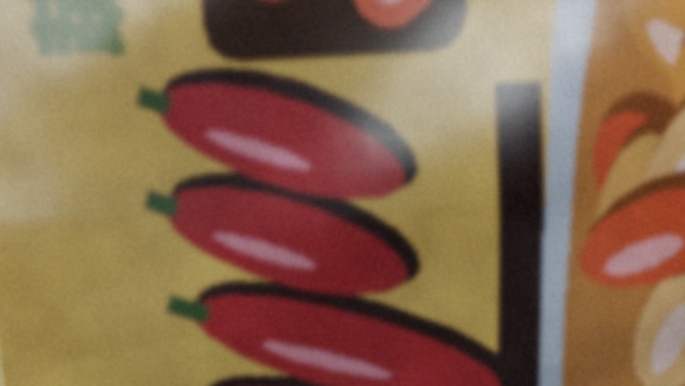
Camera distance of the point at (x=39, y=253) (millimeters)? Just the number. 139
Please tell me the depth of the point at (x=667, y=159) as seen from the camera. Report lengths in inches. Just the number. 5.6
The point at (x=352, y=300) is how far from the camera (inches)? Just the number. 5.6
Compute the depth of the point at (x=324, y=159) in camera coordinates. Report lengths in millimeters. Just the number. 138
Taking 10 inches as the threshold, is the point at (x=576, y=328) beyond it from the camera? Nope.
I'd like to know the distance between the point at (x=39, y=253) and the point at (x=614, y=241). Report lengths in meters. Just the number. 0.047
